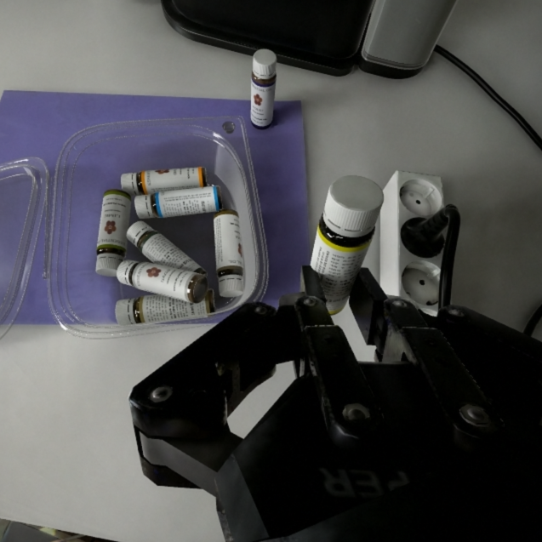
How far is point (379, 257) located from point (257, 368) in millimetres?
238

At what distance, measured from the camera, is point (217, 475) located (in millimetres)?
71

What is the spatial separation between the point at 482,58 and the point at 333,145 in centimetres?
25.7

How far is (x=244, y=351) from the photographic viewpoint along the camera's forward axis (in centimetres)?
12.9

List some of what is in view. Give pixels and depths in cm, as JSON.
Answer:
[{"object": "white cylindrical container", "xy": [349, 252], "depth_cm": 13.9}, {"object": "black power cord", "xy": [454, 219], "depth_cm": 22.2}]

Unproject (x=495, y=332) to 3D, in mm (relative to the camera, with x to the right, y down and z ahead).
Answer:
(73, 20, 109)

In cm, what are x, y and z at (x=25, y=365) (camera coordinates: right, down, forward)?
(-20.0, 7.7, 27.6)

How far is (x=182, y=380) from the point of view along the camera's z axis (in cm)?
8.7

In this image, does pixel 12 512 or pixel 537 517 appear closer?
pixel 537 517

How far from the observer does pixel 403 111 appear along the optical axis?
39.9 centimetres

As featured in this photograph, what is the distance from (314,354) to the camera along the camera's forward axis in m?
0.091

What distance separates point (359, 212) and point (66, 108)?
15.14 inches

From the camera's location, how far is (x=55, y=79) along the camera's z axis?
38.1 centimetres

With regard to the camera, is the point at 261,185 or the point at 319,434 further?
the point at 261,185

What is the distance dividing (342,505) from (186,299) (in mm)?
214

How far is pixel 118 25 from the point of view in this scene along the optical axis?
41.7 centimetres

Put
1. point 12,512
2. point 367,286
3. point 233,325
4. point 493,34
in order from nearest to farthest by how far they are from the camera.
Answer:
point 233,325, point 367,286, point 12,512, point 493,34

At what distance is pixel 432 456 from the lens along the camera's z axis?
0.229 ft
